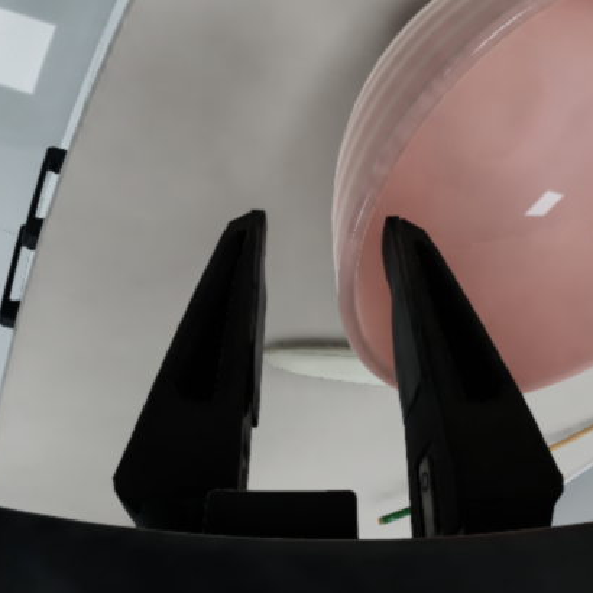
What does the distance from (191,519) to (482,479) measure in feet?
0.125

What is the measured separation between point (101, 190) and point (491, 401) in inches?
5.44

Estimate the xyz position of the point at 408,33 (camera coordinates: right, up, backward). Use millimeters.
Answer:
(24, 55, -103)

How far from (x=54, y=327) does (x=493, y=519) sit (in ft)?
0.633

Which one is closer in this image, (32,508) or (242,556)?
(242,556)

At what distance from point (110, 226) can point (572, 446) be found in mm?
474

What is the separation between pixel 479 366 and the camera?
0.090 m

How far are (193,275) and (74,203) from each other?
5.5 cm

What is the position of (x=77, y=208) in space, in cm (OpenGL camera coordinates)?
(-7.3, 2.9, -17.0)

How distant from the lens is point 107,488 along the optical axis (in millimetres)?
327

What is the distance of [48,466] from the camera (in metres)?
0.293

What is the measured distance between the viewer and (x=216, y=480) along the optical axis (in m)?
0.067

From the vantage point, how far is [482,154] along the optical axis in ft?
0.586

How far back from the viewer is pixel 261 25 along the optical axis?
0.453 feet

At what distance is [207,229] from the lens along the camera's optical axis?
0.189 m

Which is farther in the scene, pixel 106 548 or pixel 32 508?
pixel 32 508

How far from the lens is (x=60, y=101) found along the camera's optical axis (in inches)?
35.62

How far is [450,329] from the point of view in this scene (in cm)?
10.0

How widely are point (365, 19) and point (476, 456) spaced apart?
12.5 centimetres

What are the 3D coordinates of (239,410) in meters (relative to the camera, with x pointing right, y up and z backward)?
(-0.008, -0.016, -0.076)
